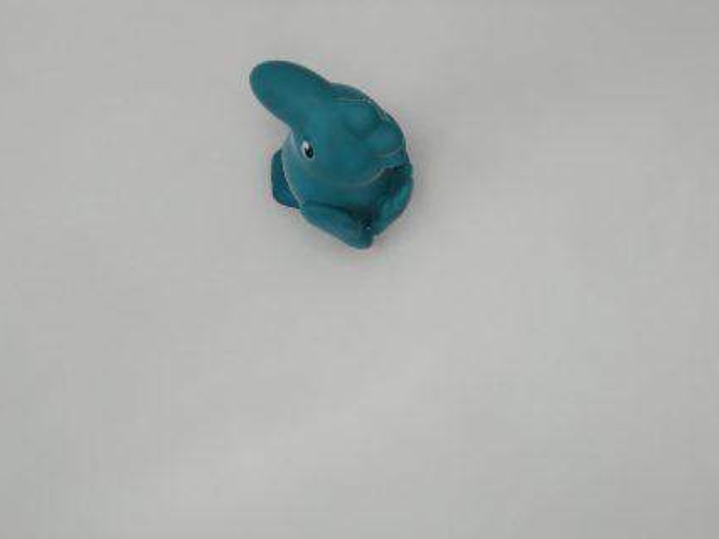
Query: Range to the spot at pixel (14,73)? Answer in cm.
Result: 21.1 cm
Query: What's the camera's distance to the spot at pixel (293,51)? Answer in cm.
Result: 22.1 cm
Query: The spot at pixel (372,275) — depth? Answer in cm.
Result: 21.0 cm
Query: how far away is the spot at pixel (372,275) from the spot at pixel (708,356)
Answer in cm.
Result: 16.0 cm
